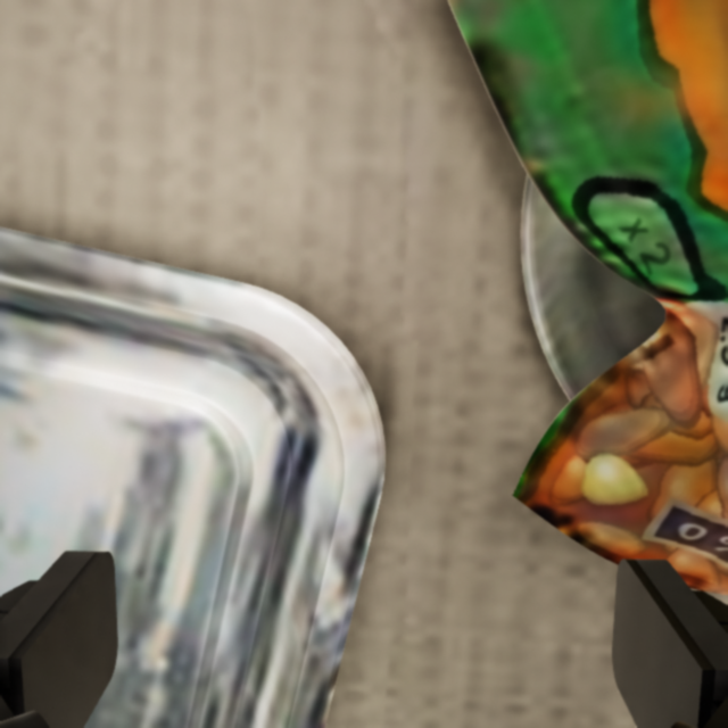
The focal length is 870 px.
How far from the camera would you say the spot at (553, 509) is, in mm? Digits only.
189
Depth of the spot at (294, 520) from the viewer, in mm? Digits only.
225
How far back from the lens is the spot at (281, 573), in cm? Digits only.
22.8
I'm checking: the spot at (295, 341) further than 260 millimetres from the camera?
no
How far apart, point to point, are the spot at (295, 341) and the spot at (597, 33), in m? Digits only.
0.092
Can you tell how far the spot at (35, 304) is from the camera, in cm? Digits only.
21.4
